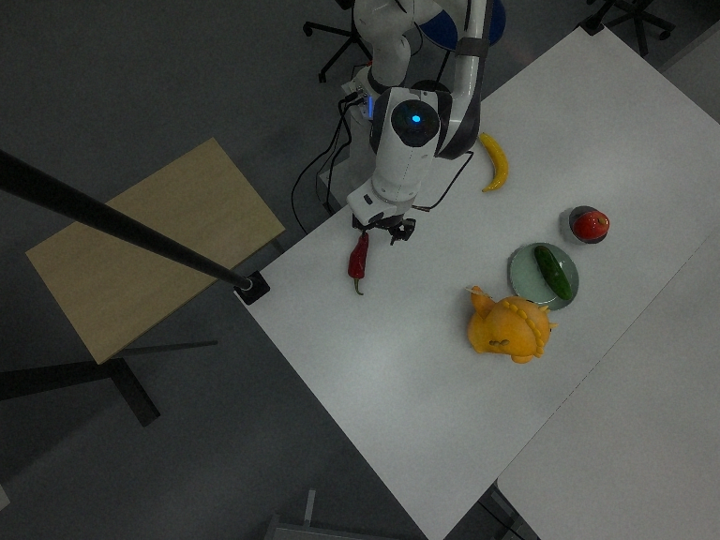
Prompt: How far away does the red apple at (590, 223) sit from the point where this was shot (mm)? Spell it out.
Response: seven hundred seventy-nine millimetres

Prompt: Which is closer to where the photo was taken from, the spot at (285, 367) or the yellow banana at (498, 159)?
Response: the yellow banana at (498, 159)

Prompt: I wonder if the green cucumber at (540, 252) is further away from the camera than the yellow dinosaur plush toy at (511, 323). Return a boolean.
Response: true

Prompt: How far away does the spot at (148, 103) sit from the point where this was shot (mm)? Spell it out.
Response: one thousand six hundred ninety-two millimetres

Prompt: How far is the red chili pepper at (353, 269) from where the picture was taken (mm)? Spell it out.
Response: seven hundred forty-three millimetres

Prompt: Checking: how far is the red apple at (590, 223) from the yellow dinosaur plush toy at (511, 323) (mm)? Spell it out.
Response: four hundred sixty-four millimetres

Prompt: Estimate the distance between the camera and the spot at (381, 419). Answer in mm. Spell it out.
Response: seven hundred seven millimetres

Prompt: Camera-to-spot at (189, 282) range (mm)? Spell it out.
Response: eight hundred six millimetres

